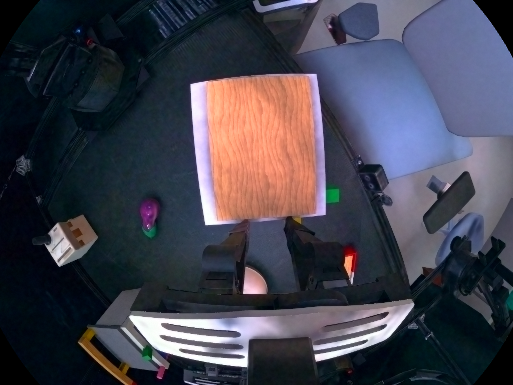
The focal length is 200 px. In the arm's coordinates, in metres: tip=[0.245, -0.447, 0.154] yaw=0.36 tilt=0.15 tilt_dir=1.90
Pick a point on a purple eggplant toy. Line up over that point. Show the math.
Purple eggplant toy: at (152, 209)
Going straight down, the gripper lands at: (261, 188)
Error right in the picture ≈ -0.198 m
Error up in the picture ≈ -0.031 m
Picture right, in the arm's axes = (cos(yaw), sin(yaw)) = (cos(0.36), sin(0.36)) = (0.936, 0.352)
Picture up, in the arm's axes = (-sin(yaw), cos(yaw)) = (-0.352, 0.936)
Move = error right × picture right + error up × picture up = -0.198 × (0.936, 0.352) + (-0.031) × (-0.352, 0.936) = (-0.174, -0.099) m
Target = tip + move = (0.245, -0.447) + (-0.174, -0.099) = (0.071, -0.546) m
Length of the move = √((-0.174)² + (-0.099)²) = 0.200 m
Lined up before the move (within 0.02 m)? 0.200 ≥ 0.02, so no
